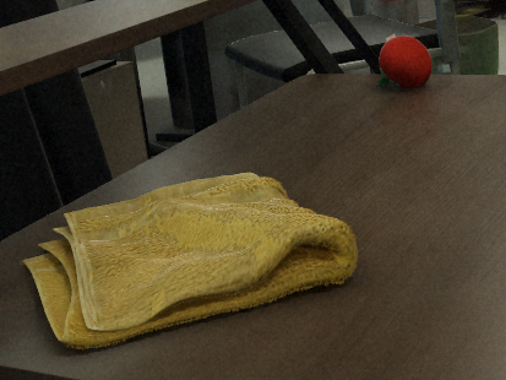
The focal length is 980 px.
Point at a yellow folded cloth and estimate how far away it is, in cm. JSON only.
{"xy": [134, 278], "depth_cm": 57.3}
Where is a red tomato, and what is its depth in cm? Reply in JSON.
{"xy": [395, 58], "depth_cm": 97.7}
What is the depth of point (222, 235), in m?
0.596
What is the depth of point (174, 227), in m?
0.636
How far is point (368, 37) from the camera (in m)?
2.570
